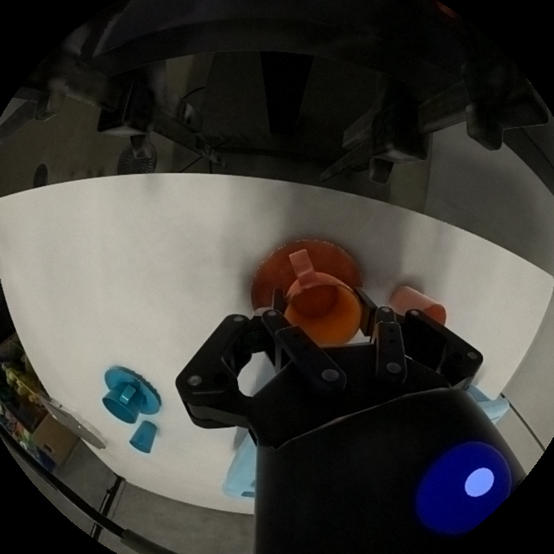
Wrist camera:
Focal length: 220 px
Query: Which has more distance from the camera: the blue saucer @ 148,408 or point 88,414? Answer in JSON.
Result: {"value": "point 88,414"}
Query: How far is point 441,234 to the blue small cup @ 139,441, in m? Answer in JSON.
Result: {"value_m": 0.497}
Query: At what distance from the camera does the blue small cup @ 139,441 appear, in m? Answer in JSON.
Result: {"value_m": 0.236}
Query: Is point 485,296 nearer than 0.5 metres to the camera or not? Answer in JSON.
Result: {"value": true}
